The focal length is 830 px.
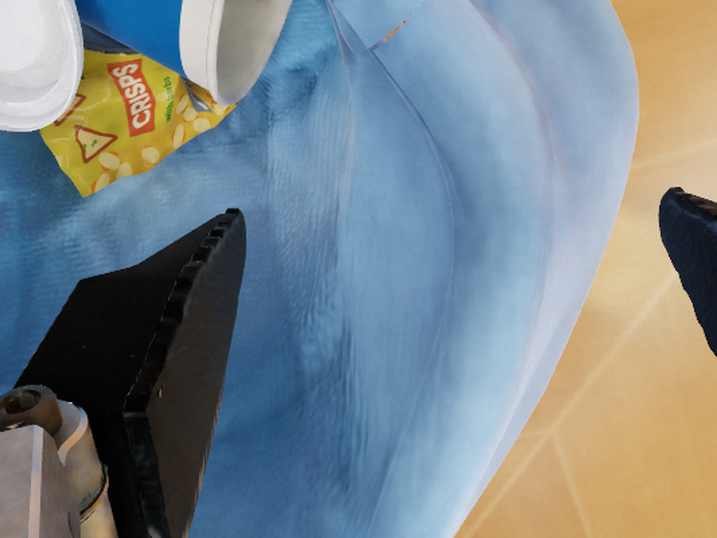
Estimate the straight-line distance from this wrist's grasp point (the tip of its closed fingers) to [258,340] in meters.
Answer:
0.116

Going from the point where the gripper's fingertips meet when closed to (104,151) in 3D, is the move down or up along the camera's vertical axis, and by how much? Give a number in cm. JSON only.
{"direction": "up", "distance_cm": 3.8}

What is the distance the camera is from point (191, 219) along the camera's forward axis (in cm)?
32.7

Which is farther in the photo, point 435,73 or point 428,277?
point 428,277

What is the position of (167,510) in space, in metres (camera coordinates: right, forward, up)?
(-0.019, 0.081, -0.024)

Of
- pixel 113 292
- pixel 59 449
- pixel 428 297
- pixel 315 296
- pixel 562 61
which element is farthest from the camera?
pixel 315 296

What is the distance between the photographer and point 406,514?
12.8 cm

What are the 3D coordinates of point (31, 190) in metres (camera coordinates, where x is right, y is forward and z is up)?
(-0.129, 0.332, 0.031)

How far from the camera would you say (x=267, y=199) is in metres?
0.310

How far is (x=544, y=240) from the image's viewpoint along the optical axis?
111 mm

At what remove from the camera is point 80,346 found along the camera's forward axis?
0.281ft

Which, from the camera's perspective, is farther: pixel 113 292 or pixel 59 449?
pixel 113 292

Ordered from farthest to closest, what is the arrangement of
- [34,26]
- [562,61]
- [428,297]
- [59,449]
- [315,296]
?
[34,26] > [315,296] > [428,297] > [562,61] > [59,449]

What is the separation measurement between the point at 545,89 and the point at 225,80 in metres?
0.207

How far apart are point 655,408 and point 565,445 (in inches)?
2.07

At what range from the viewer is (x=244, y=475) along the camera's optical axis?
0.204 m

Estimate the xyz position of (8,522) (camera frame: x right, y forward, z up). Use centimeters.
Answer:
(-2.1, 5.0, -1.5)

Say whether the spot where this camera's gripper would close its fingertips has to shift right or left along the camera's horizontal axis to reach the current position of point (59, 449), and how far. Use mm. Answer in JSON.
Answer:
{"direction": "left", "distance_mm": 39}

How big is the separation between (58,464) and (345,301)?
13.6 cm

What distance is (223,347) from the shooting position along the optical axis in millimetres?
112

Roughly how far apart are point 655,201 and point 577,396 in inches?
4.61

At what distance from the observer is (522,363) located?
0.117 m

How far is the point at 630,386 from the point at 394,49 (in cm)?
36.1

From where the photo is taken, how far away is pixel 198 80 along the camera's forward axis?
281mm

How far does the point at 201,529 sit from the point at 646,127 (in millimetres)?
250

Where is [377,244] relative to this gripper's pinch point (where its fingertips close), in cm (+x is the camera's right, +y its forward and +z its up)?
(-1.1, 4.8, -0.4)
